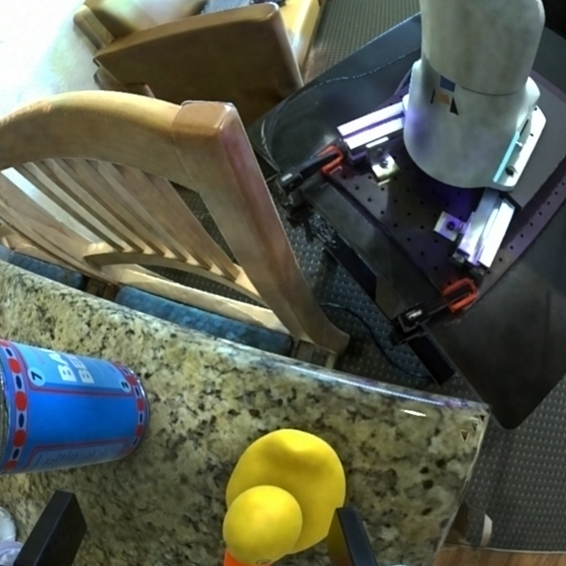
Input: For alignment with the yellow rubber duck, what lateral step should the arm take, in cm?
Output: 3.4cm right
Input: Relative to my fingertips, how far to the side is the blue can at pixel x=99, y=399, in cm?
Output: 6.5cm left
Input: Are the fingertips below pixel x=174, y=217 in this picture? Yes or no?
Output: yes
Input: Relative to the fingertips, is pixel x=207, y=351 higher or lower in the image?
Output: higher
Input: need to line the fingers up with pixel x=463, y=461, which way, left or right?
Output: right
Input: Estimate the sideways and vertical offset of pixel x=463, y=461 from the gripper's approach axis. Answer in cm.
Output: 13.3cm right, then 2.6cm down
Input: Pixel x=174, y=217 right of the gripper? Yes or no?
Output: no
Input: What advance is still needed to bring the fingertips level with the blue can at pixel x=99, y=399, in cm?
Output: 6.9cm
